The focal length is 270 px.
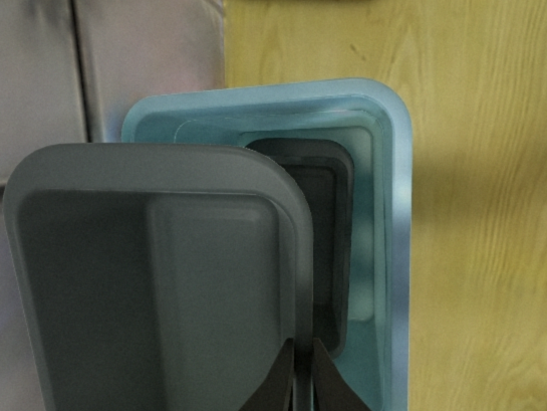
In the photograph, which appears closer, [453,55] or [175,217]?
[175,217]

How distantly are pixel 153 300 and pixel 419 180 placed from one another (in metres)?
0.294

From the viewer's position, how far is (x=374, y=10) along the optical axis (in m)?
0.270

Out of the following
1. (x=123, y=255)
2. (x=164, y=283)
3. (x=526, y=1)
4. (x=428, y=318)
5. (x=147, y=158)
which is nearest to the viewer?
(x=147, y=158)

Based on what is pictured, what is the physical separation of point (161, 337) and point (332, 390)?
6.18 inches

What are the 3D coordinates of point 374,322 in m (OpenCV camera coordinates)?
(0.135, 0.147, 0.355)

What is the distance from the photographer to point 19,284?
13.4 centimetres

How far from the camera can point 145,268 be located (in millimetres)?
184

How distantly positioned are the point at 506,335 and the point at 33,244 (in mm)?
461

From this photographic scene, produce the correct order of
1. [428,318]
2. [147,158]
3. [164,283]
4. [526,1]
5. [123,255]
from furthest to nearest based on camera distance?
1. [428,318]
2. [526,1]
3. [164,283]
4. [123,255]
5. [147,158]

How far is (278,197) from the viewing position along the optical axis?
3.84 inches

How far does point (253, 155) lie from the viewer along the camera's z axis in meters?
0.095

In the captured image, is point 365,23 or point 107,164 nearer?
point 107,164

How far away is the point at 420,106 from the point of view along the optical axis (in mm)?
283

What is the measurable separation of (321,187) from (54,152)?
0.265 metres

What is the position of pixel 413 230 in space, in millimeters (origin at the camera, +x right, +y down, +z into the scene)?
(178, 29, 326)

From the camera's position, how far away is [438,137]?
0.939 feet

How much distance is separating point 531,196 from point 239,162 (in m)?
0.351

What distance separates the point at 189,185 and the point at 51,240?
81 millimetres

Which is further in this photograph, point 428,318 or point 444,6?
point 428,318

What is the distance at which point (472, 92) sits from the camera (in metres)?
0.262

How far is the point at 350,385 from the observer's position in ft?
0.992

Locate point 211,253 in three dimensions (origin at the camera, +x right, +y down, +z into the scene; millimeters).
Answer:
(-37, 28, 178)
